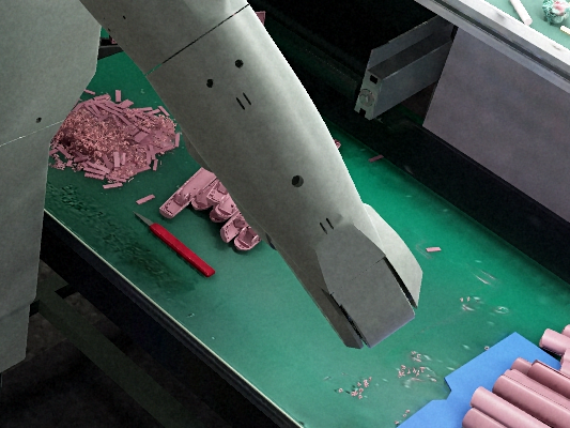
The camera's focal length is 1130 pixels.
Which of the long pink rounded bar at (565, 342) and the surface at (143, 368) is the camera farther from?
Answer: surface at (143, 368)
Quick one: the surface at (479, 350) nearer the lens than the surface at (352, 346)?
Answer: Nope
Say the depth of the surface at (422, 391). (Unit: feet) Digits only.
Answer: 4.7
Need depth of the red handled knife at (205, 269) from the camera. (Unit: feet) Digits only.
Answer: 5.0
Estimate the camera's range to the surface at (301, 353). (Unit: feet) Digits only.
Answer: 4.7
how far between the red handled knife at (205, 269) and the long pink rounded bar at (565, 342)
(Unit: feet) Digits only.
Answer: 1.6
